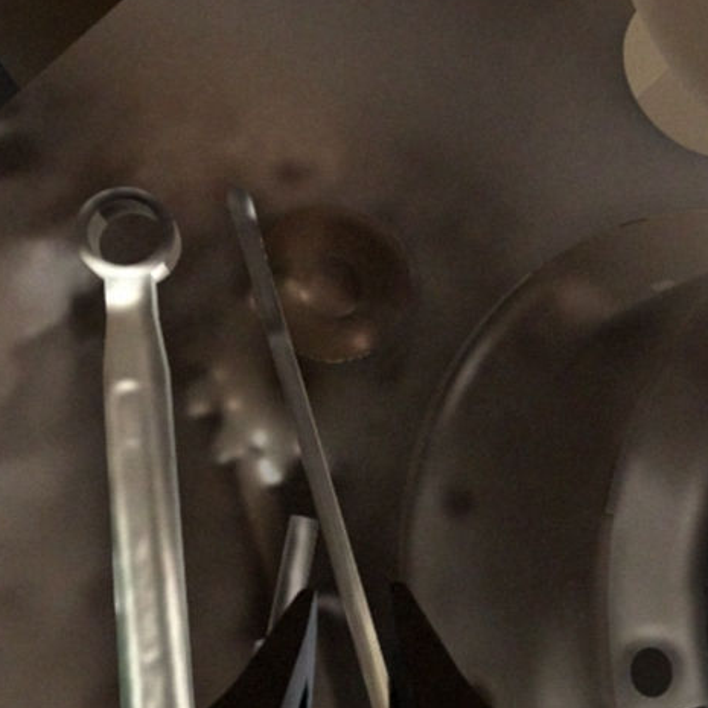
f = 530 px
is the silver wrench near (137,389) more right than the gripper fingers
no
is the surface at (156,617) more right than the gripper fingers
no
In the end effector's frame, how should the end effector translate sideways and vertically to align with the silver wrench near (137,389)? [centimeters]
5.9cm to the left, 2.7cm up
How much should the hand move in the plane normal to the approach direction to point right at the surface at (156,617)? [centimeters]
5.0cm to the left, 2.4cm down
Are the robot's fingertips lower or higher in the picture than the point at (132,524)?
lower
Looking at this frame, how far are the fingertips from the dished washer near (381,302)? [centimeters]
about 9.0cm
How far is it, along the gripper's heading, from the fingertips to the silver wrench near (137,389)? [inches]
about 1.9in
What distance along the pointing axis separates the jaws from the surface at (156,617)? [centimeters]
about 2.1cm
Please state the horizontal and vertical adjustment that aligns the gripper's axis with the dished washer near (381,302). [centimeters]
0.7cm to the right, 4.4cm up
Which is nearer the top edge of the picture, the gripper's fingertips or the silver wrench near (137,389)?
the silver wrench near (137,389)
